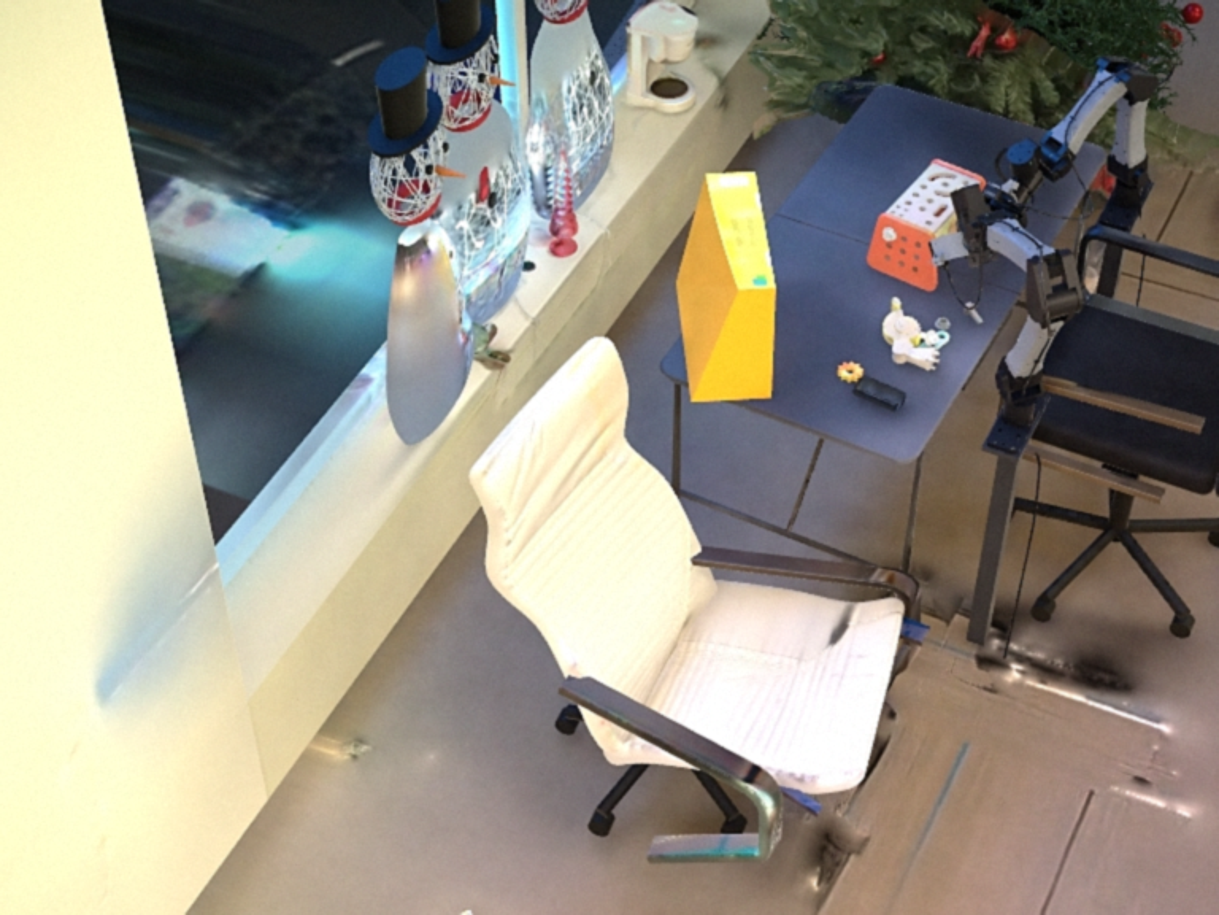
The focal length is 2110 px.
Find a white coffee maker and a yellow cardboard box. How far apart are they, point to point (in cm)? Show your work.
White coffee maker: pixel (657, 86), depth ≈ 580.5 cm
Yellow cardboard box: pixel (713, 316), depth ≈ 439.5 cm
Offset across the image ≈ 73.1 cm
Depth offset = 580.5 − 439.5 = 141.0 cm
Total distance = √(offset across the image² + depth offset²) = √(73.1² + 141.0²) = 158.8 cm
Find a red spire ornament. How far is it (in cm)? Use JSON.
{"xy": [562, 186], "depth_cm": 523.6}
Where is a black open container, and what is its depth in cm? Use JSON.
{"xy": [872, 385], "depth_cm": 447.0}
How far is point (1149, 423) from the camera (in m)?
4.598
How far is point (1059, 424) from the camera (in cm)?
460.0
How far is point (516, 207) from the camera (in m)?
5.063
